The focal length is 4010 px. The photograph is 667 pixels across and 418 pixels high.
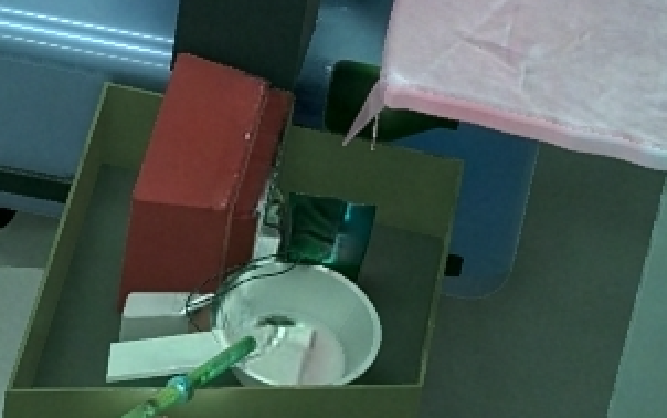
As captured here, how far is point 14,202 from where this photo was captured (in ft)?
15.322

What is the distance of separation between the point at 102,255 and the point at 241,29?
294mm

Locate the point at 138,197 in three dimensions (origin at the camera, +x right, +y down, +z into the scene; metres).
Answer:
(-0.208, -0.012, 4.269)

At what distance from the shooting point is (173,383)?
411.5cm

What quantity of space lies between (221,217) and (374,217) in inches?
7.70

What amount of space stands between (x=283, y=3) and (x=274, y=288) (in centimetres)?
32.2

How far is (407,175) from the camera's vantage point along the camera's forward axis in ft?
14.789

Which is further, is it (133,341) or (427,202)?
(427,202)

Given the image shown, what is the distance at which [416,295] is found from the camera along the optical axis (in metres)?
4.470

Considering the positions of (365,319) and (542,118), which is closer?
(542,118)

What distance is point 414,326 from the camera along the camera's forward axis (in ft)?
14.534

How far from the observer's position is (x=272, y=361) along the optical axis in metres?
4.294

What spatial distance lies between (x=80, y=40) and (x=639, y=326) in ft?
2.350

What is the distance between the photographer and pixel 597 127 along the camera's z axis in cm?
398.2

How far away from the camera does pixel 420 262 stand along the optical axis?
4.514m

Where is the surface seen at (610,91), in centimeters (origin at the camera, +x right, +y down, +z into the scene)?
(27.8, -11.7, 402.8)
